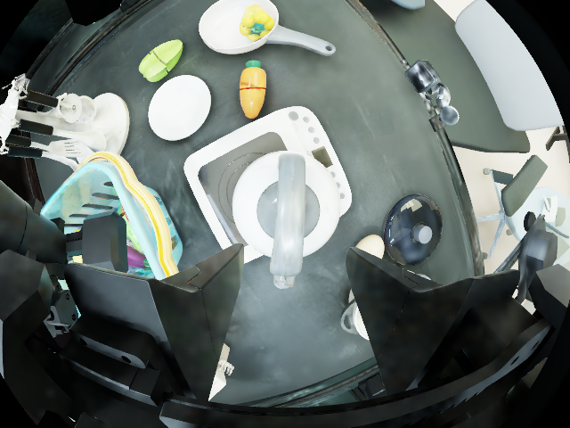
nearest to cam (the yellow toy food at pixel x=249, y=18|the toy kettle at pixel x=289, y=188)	The toy kettle.
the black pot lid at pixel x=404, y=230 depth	29.9 cm.
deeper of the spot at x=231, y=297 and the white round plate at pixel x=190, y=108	The white round plate at pixel x=190, y=108.
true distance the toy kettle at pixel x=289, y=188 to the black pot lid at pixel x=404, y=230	23.1 cm.
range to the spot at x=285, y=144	26.1 cm.
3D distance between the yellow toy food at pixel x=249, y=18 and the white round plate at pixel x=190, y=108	15.3 cm.
